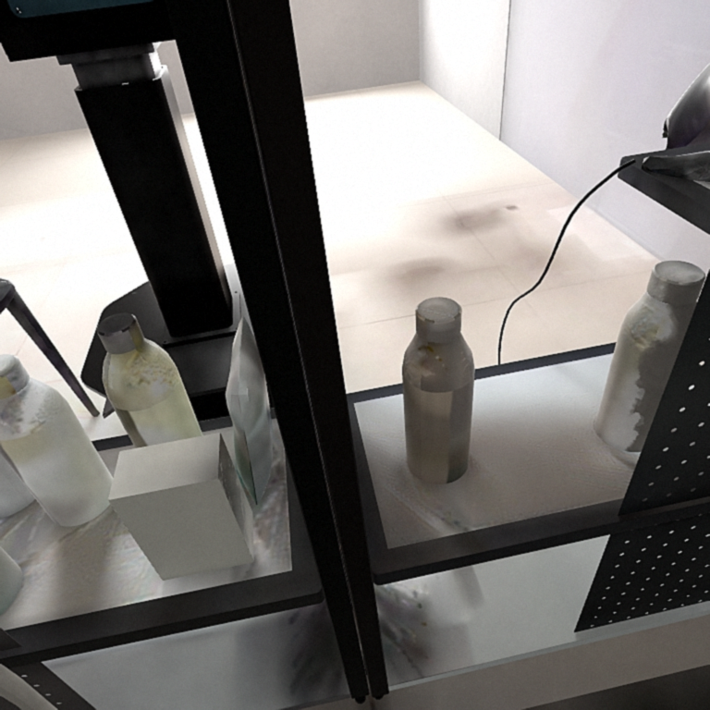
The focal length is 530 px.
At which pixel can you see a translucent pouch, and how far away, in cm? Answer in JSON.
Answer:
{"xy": [258, 421], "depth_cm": 61.5}

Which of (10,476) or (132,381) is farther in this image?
(10,476)

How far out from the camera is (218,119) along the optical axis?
27.6cm

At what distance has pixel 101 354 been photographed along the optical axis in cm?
117.7

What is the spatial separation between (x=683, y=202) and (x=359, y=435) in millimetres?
478

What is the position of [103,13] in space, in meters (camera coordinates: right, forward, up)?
(-0.383, 0.799, 0.519)

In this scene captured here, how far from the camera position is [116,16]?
31.66 inches

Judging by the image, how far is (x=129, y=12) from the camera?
2.639 ft

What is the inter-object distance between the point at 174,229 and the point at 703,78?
1.023m

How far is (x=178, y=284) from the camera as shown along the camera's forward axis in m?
1.103

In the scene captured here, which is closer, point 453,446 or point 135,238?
point 453,446

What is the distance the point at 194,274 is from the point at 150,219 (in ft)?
0.455

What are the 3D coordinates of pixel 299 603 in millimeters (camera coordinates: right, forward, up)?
(-61, 583, -275)

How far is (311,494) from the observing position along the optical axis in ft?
1.567

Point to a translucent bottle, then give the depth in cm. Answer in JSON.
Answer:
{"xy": [449, 410], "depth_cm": 58.7}

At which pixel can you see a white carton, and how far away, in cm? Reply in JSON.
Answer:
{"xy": [168, 511], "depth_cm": 52.6}

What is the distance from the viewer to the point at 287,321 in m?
0.360

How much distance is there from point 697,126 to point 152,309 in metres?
1.227

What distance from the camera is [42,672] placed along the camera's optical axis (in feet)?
1.971

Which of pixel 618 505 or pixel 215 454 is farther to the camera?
pixel 618 505
